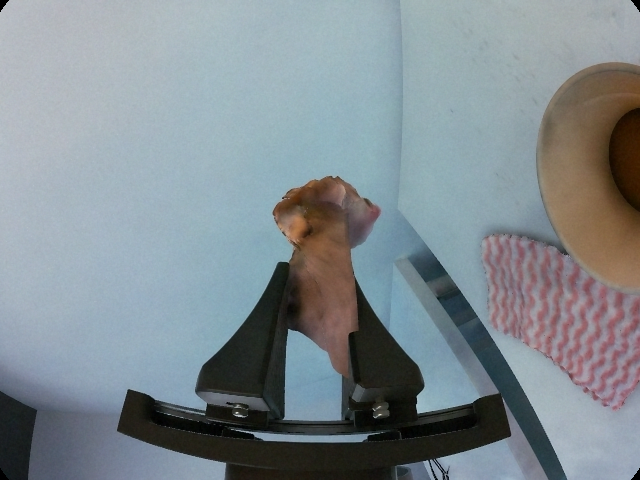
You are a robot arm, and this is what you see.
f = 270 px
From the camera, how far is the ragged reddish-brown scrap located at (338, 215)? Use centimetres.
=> The distance between the lens and the ragged reddish-brown scrap located at (338, 215) is 14.9 cm.
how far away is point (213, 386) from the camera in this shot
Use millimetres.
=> Looking through the camera, point (213, 386) is about 66 mm away.
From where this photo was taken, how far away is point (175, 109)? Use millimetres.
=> Point (175, 109) appears at a camera distance of 241 mm.
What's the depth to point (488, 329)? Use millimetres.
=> The estimated depth of point (488, 329) from the camera is 259 mm.
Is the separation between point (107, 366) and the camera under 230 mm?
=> no
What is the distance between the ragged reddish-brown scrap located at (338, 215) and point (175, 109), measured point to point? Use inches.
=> The 3D distance between the ragged reddish-brown scrap located at (338, 215) and point (175, 109) comes to 9.0 in.
